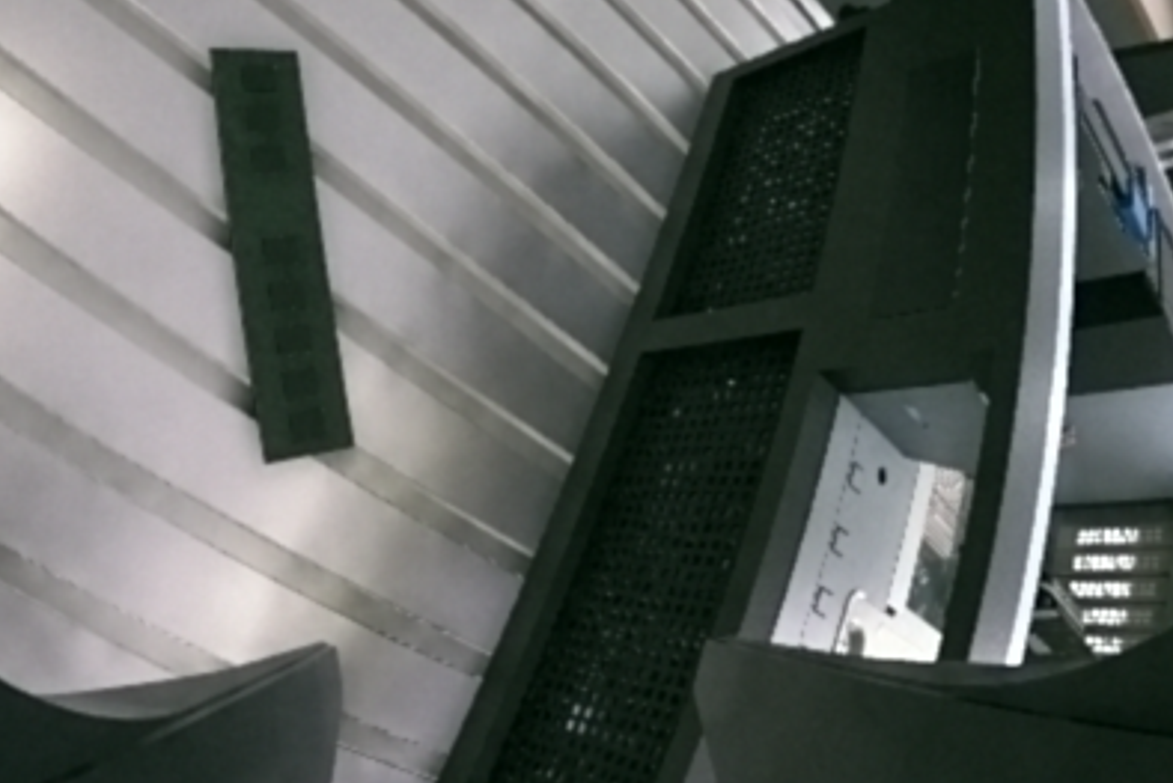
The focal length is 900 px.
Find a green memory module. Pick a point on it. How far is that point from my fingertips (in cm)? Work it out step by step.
Where the fingertips would meet: pixel (523, 669), depth ≈ 11.7 cm
Green memory module: pixel (287, 379), depth ≈ 27.2 cm
Forward = object depth - fingertip depth = 27.2 - 11.7 = 15.5 cm
Right of the fingertips ≈ -6.3 cm
Down from the fingertips ≈ -2.5 cm
Distance = sqrt(forward^2 + right^2 + down^2) = sqrt(15.5^2 + (-6.3)^2 + (-2.5)^2) = 16.9 cm
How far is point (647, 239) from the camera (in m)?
0.38
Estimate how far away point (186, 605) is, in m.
0.24
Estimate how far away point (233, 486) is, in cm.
26.0
